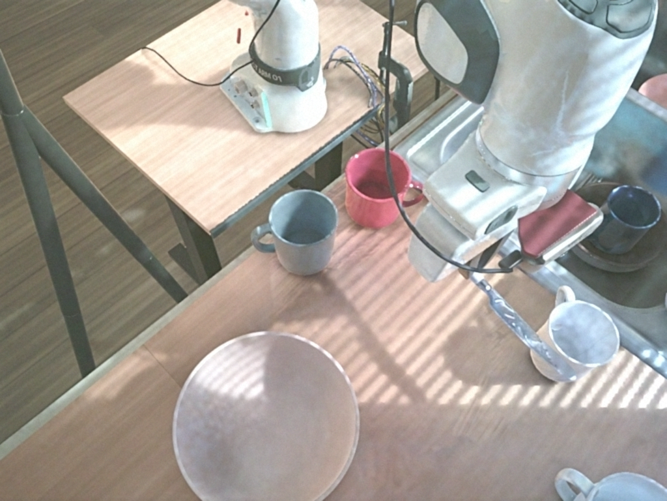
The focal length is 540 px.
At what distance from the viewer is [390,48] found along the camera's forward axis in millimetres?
472

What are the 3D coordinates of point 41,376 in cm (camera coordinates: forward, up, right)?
(157.6, -36.7, -85.4)

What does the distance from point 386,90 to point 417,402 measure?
379mm

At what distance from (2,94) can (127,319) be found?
1197 millimetres

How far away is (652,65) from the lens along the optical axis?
120.7 cm

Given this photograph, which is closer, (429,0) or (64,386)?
(429,0)

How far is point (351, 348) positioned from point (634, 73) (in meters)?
0.452

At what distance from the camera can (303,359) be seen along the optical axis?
63.0 centimetres

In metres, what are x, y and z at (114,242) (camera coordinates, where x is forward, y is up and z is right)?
(1.810, 0.025, -0.734)

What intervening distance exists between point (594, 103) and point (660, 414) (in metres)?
0.482

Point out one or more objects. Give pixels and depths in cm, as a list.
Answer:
- bowl (269, 413): 63.5 cm
- knife (522, 327): 58.4 cm
- grey mug (305, 238): 76.4 cm
- dark mug (638, 205): 95.4 cm

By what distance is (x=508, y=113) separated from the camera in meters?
0.384

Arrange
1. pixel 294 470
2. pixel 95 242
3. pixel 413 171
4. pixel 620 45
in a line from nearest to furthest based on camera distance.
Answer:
pixel 620 45 → pixel 294 470 → pixel 413 171 → pixel 95 242

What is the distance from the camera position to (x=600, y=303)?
2.386 feet

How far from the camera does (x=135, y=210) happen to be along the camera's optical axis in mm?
1879

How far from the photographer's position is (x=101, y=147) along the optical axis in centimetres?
202.0

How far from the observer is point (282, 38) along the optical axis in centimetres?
86.4

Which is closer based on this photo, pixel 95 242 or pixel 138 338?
pixel 138 338
